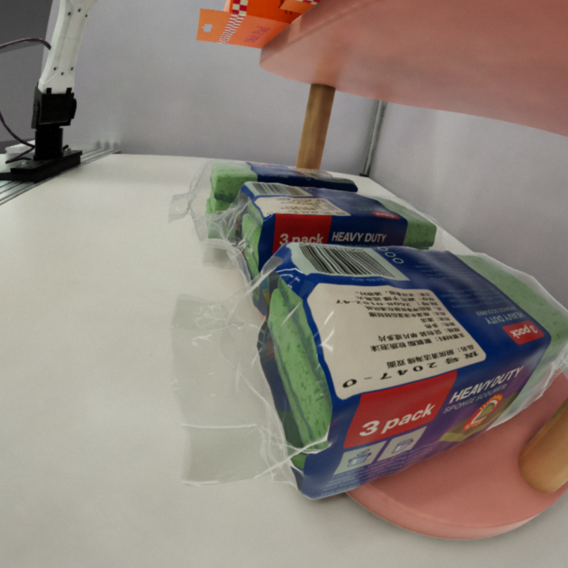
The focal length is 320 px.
the spot at x=354, y=42 z distance from camera (m): 0.123
estimated depth of the spot at x=456, y=95 (m): 0.174
farther of the spot at x=403, y=308 and the spot at x=122, y=305: spot at x=122, y=305
lens-to-spot at x=101, y=422 distance (m): 0.121
